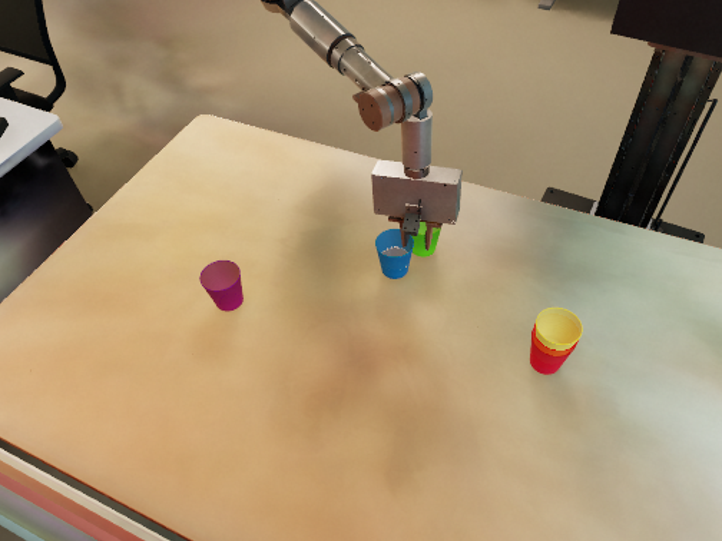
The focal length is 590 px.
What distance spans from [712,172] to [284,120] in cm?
186.5

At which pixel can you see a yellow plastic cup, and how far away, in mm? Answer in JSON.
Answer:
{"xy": [569, 329], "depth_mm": 981}

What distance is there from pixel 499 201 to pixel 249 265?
56.3 cm

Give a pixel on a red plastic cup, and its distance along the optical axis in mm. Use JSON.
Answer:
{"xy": [540, 365], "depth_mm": 994}

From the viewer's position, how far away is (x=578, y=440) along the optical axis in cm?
93.8

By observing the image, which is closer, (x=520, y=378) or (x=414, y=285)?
(x=520, y=378)

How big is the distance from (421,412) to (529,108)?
6.947 ft

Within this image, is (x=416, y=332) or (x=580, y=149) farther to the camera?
(x=580, y=149)

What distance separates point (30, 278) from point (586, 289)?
3.683 feet

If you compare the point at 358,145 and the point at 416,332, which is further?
the point at 358,145

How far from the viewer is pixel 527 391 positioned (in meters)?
1.000

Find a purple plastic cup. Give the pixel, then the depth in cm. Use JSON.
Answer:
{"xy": [224, 286], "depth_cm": 116.6}

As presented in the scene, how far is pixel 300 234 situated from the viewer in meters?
1.269

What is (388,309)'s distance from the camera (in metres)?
1.127

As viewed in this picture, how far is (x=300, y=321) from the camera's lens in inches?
44.14

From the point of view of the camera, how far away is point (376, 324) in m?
1.107

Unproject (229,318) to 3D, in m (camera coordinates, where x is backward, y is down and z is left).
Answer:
(-1.134, 0.093, 0.251)

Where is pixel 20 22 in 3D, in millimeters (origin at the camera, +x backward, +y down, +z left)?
(-2113, -861, 1179)

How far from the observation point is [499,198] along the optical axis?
1.309 metres

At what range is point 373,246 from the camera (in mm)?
1234
